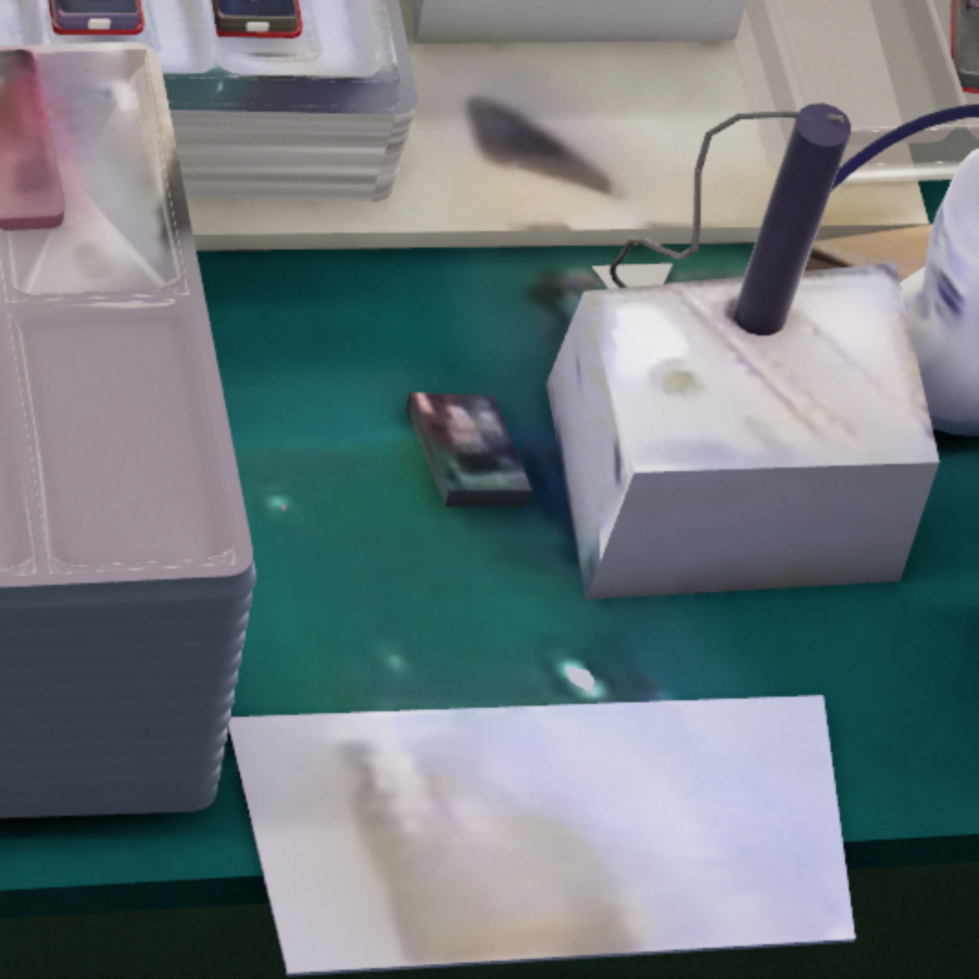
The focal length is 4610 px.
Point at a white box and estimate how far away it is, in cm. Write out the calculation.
Location: (693, 424)
Edge pixels: (550, 398), (910, 332)
Span in the image = √((910 − 550)² + (398 − 332)²) = 366 px
Real span ≈ 19.6 cm
Distance from the camera = focal length × real span ÷ span in the image = 4610 × 19.6 ÷ 366 = 246.9 cm
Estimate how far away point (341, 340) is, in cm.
251.6
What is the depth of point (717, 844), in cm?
231.1
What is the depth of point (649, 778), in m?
2.334
